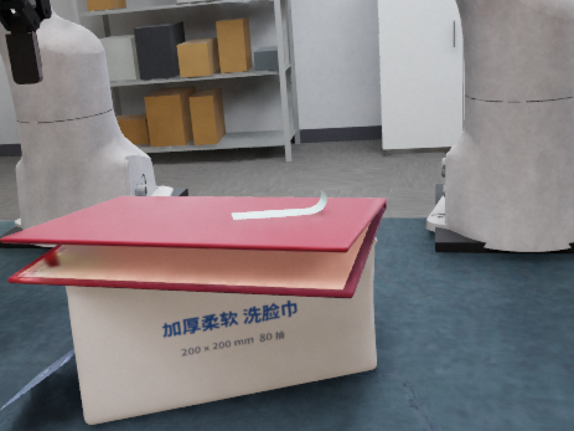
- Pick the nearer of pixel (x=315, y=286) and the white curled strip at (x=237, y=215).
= pixel (x=315, y=286)
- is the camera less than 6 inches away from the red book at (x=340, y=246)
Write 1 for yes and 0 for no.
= 0
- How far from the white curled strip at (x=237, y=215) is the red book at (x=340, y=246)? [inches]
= 4.4
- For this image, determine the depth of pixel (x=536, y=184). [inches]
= 26.1
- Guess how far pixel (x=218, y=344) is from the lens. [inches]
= 18.3
